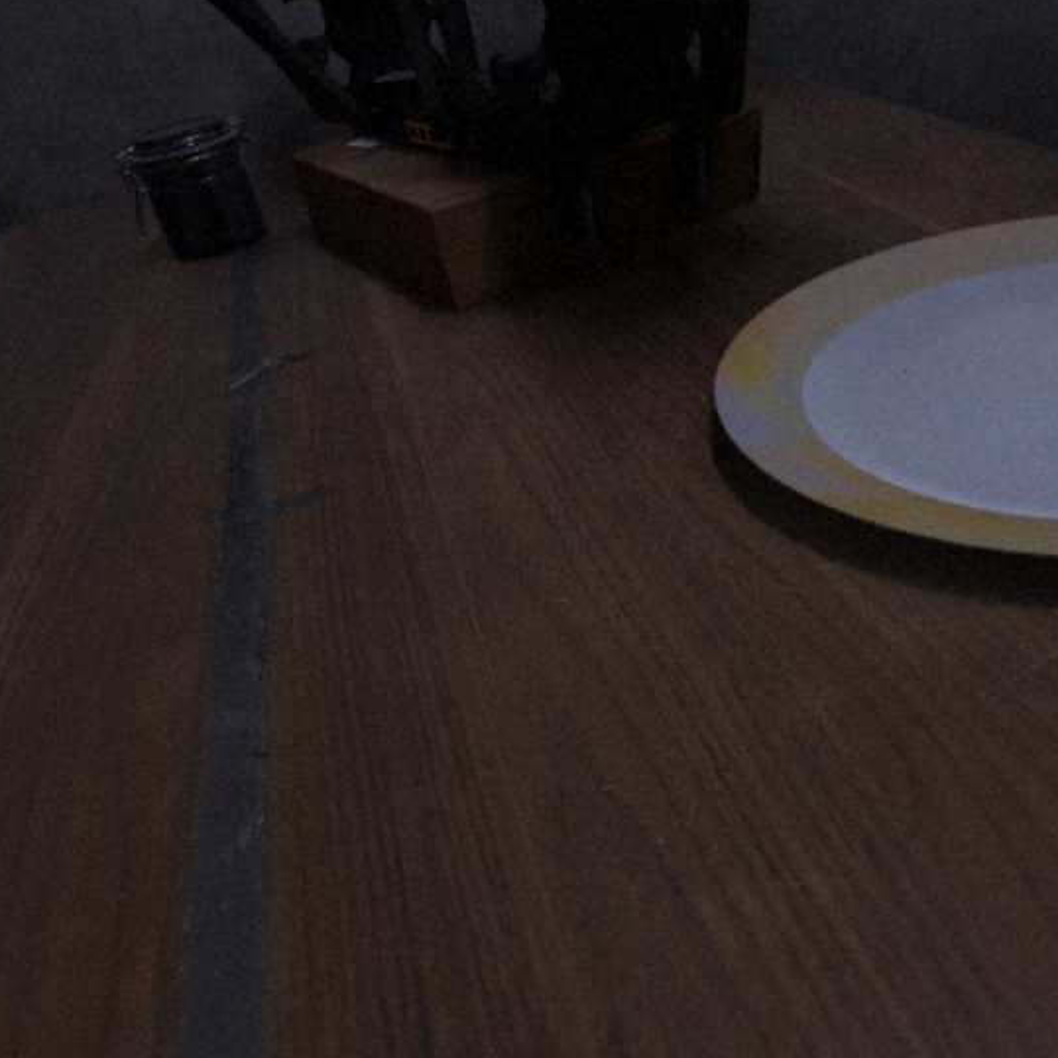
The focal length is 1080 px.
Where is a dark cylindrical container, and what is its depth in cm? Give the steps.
Pixel: (213, 211)
Edges: (177, 122), (211, 257)
Apparent size = √((211 − 177)² + (257 − 122)²) = 139 px
Actual size ≈ 10.6 cm
Depth = focal length × actual size / apparent size = 1080 × 10.6 / 139 = 82.4 cm
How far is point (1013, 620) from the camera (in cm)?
28.9
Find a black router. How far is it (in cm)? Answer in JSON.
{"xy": [417, 109], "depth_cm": 66.1}
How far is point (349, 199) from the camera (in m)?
0.685
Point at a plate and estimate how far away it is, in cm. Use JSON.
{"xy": [838, 398], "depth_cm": 40.9}
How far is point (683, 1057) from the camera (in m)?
0.204
